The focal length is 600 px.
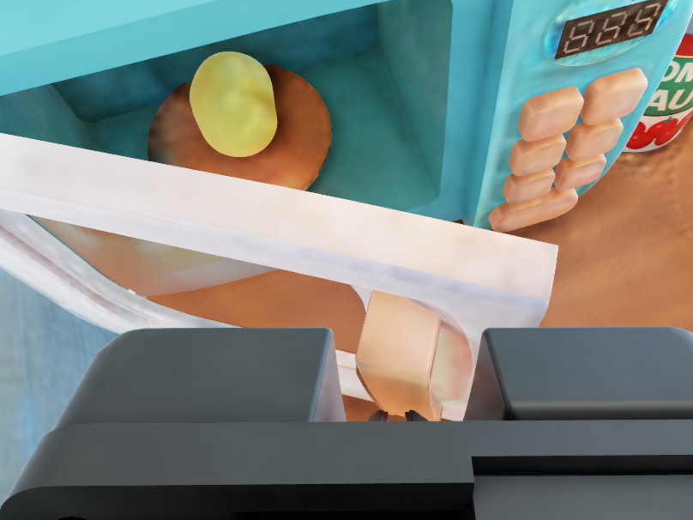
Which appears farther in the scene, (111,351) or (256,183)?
(256,183)

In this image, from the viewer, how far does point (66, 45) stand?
0.14 m

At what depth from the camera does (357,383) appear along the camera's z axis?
0.23 meters

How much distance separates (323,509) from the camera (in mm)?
40

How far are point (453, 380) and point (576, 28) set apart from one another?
108 millimetres

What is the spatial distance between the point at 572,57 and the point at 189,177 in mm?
114

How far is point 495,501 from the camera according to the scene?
0.124 feet

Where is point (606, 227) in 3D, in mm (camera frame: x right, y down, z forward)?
(125, -15, 277)

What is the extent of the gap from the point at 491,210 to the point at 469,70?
3.15 inches

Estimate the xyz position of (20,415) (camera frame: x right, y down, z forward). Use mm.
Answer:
(-170, 82, 329)

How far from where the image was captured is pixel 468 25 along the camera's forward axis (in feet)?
0.55

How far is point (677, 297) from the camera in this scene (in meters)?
0.26

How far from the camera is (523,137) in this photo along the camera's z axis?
0.20 m

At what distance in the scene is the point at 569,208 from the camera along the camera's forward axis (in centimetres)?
25.5

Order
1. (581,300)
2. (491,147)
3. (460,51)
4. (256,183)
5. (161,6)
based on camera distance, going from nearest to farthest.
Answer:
1. (256,183)
2. (161,6)
3. (460,51)
4. (491,147)
5. (581,300)

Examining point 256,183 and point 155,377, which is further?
point 256,183

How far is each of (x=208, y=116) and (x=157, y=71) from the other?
51mm

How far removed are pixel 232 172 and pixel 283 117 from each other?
35 millimetres

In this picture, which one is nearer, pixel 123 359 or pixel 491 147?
pixel 123 359

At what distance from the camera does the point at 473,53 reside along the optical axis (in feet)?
0.58

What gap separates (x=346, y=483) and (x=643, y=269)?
0.27m

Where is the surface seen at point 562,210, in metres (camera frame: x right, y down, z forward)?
(0.095, -0.022, 0.255)

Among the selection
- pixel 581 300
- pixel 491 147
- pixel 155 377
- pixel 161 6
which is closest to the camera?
pixel 155 377
